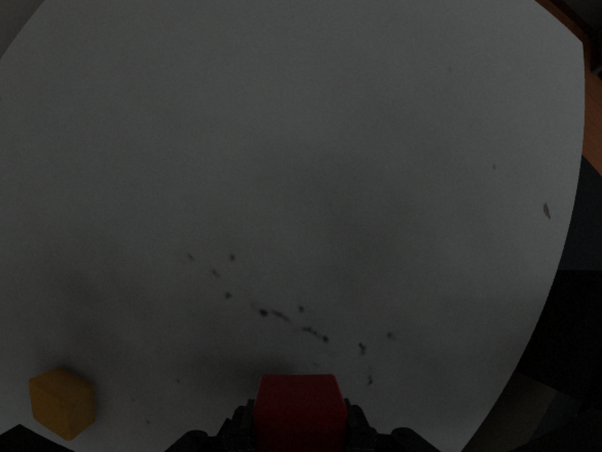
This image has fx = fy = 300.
### how much to nudge the hand left or right for the yellow block seen at <63, 407>
19.1 cm to the left.

### by how far is the yellow block seen at <63, 407> above or below the gripper axis in the wrist cam image
3.5 cm down.

### remaining end effector advance to the yellow block seen at <63, 407>?
0.5 cm.

